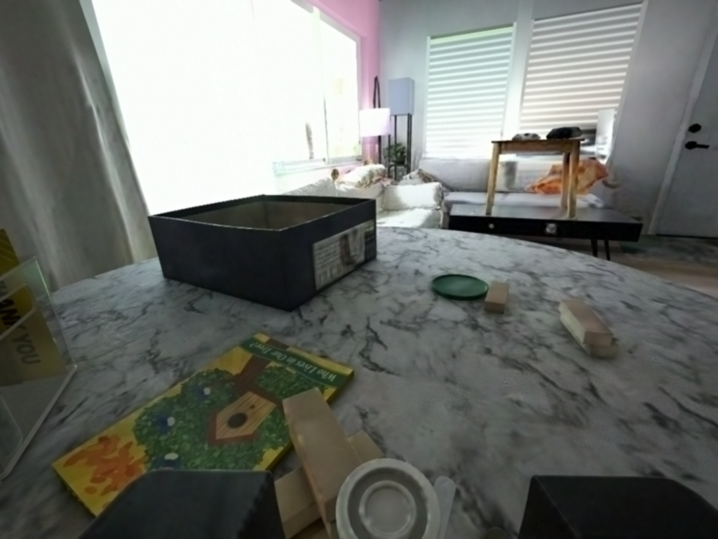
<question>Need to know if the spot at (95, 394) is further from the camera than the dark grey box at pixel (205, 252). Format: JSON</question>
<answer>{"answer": false}</answer>
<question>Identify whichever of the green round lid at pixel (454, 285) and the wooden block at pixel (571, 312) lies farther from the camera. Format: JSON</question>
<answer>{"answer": "green round lid"}</answer>
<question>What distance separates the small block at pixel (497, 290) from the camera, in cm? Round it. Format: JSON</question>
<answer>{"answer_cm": 46}</answer>
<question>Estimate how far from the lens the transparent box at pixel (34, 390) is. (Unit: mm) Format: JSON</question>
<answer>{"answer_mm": 273}</answer>
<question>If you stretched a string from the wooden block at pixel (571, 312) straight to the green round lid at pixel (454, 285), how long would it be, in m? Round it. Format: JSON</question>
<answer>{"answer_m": 0.17}</answer>
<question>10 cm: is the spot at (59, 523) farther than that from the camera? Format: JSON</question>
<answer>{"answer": true}</answer>
